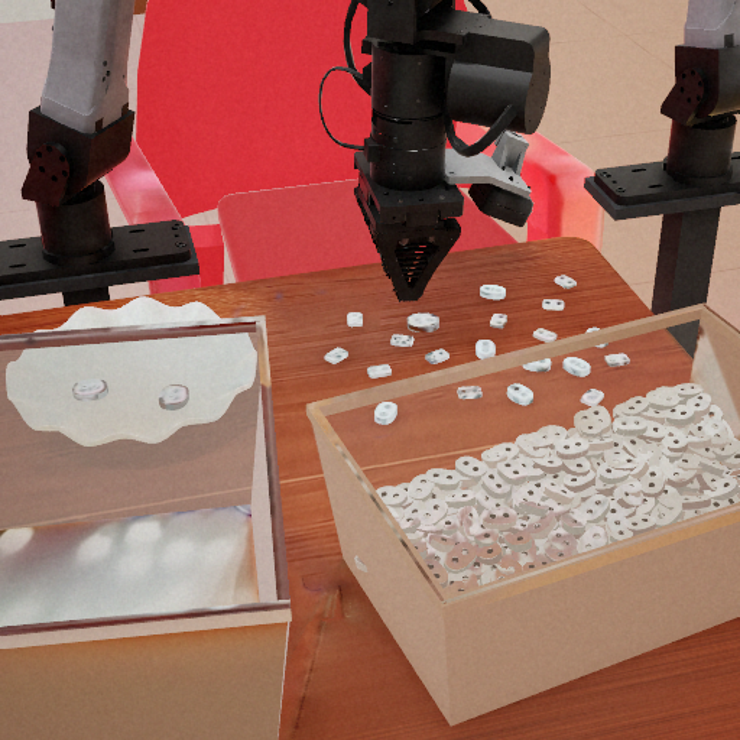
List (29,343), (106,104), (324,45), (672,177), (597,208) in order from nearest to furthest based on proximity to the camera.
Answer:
(29,343), (106,104), (672,177), (597,208), (324,45)

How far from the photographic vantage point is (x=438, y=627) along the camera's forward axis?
2.052ft

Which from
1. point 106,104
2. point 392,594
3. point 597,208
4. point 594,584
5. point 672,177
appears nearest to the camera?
point 594,584

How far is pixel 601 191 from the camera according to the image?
4.051 ft

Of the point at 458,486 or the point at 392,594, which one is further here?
the point at 458,486

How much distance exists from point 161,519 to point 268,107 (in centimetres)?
88.1

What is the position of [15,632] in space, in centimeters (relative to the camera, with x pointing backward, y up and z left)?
(-54.7, -11.7, 15.8)

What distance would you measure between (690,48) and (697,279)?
0.253 m

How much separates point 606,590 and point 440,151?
390 millimetres

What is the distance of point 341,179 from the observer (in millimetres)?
1647

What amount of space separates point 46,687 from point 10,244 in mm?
645

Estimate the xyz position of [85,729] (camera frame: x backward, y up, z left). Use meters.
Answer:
(-0.608, -0.178, 0.141)

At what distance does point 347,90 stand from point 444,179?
700 millimetres

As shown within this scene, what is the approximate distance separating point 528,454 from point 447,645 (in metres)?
0.202

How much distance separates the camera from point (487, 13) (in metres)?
0.883

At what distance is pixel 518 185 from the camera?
0.940m

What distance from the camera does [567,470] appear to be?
0.792 metres

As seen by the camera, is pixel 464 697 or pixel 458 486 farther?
pixel 458 486

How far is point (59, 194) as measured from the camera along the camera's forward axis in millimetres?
1048

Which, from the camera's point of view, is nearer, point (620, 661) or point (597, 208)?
point (620, 661)

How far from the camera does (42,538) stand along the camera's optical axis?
0.808m

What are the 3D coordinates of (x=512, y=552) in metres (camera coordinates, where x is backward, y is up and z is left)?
(-0.754, -0.113, -0.088)

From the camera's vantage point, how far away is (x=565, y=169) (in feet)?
4.371
